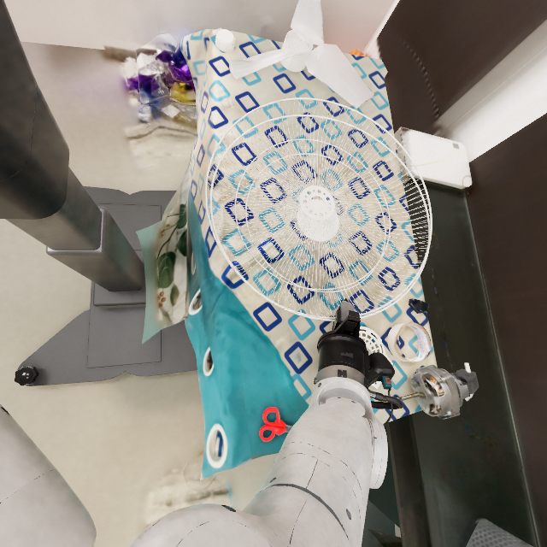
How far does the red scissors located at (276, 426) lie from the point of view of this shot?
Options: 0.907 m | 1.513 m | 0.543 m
0.543 m
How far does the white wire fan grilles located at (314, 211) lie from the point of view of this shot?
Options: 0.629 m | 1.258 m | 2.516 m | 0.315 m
0.629 m
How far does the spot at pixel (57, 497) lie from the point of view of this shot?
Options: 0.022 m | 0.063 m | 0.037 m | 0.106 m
0.106 m
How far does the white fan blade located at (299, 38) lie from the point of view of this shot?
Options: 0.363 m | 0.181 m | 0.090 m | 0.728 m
0.728 m
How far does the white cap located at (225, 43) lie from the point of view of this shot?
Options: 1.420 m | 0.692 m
0.692 m
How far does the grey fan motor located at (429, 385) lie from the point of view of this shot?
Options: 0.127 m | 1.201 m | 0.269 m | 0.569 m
0.569 m
